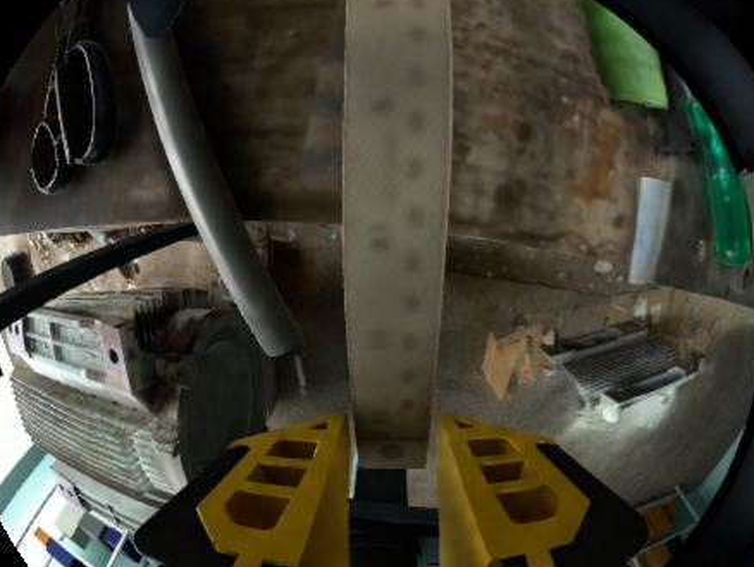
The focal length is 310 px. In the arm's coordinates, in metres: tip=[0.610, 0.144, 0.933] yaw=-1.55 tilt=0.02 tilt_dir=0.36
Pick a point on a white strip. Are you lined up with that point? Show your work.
White strip: pixel (651, 223)
Going straight down, the gripper lands at: (394, 202)
Offset right in the image ≈ 0.118 m
Offset up in the image ≈ 0.065 m (measured in the arm's xy plane; from this camera angle, the point appears below the landing spot)
Image right, in the arm's axes = (cos(yaw), sin(yaw)) = (cos(-1.55), sin(-1.55)) = (0.021, -1.000)
Image up, in the arm's axes = (-sin(yaw), cos(yaw)) = (1.000, 0.021)
Move = offset right * image right + offset up * image up = 0.118 * (0.021, -1.000) + 0.065 * (1.000, 0.021) = (0.067, -0.117) m
Target = tip + move = (0.610, 0.144) + (0.067, -0.117) = (0.677, 0.027) m
Distance to move = sqrt(0.067^2 + (-0.117)^2) = 0.135 m
Lined up (within 0.02 m)? 0.135 >= 0.02, so no
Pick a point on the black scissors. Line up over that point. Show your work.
Black scissors: pixel (86, 140)
Going straight down, the gripper lands at: (394, 202)
Offset right in the image ≈ -0.159 m
Offset up in the image ≈ 0.111 m
Image right, in the arm's axes = (cos(yaw), sin(yaw)) = (cos(-1.55), sin(-1.55)) = (0.021, -1.000)
Image up, in the arm's axes = (-sin(yaw), cos(yaw)) = (1.000, 0.021)
Move = offset right * image right + offset up * image up = -0.159 * (0.021, -1.000) + 0.111 * (1.000, 0.021) = (0.108, 0.161) m
Target = tip + move = (0.610, 0.144) + (0.108, 0.161) = (0.718, 0.305) m
Distance to move = sqrt(0.108^2 + 0.161^2) = 0.194 m
Lined up already (within 0.02 m)? 0.194 >= 0.02, so no
